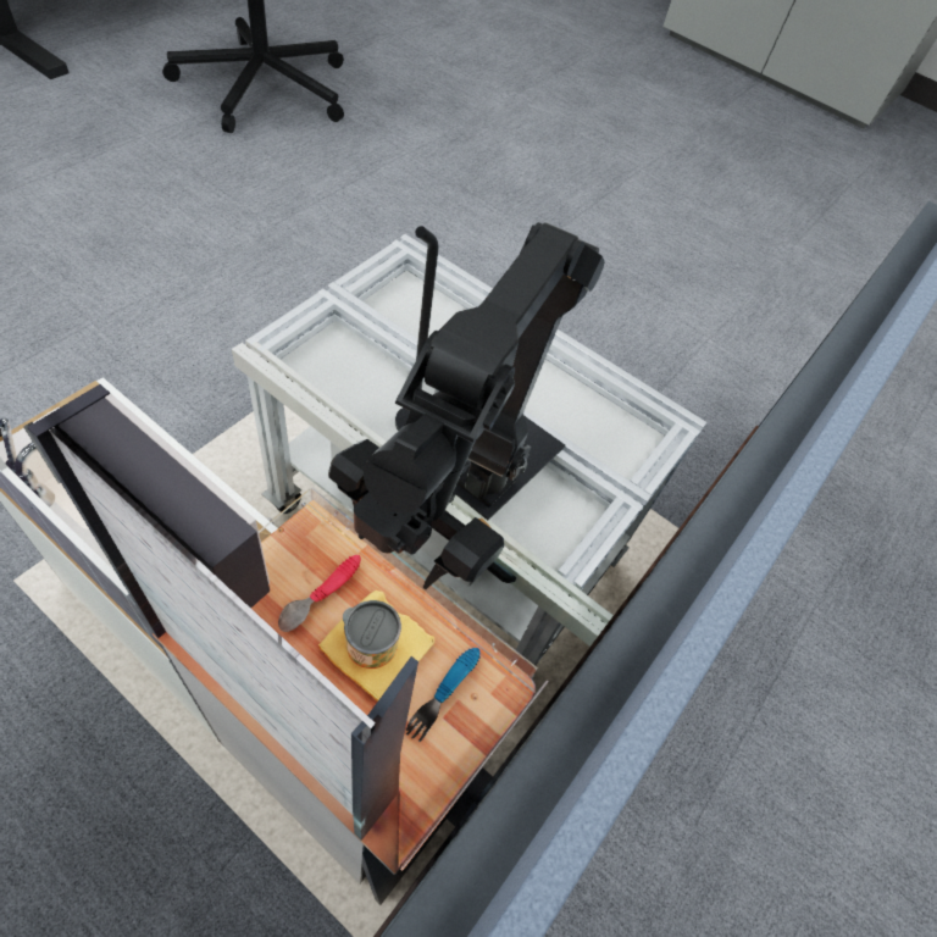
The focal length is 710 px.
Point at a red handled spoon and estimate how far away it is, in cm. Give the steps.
Position in the image: (293, 620)
Edge pixels: (279, 627), (358, 555)
Apparent size = √((358 - 279)² + (627 - 555)²) = 107 px
Actual size ≈ 13.4 cm
Distance from the camera = focal length · actual size / apparent size = 710 · 13.4 / 107 = 88.9 cm
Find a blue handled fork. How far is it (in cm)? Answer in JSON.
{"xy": [463, 664], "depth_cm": 87.9}
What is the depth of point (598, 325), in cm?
206.8
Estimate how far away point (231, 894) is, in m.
1.169
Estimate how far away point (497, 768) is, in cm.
133.1
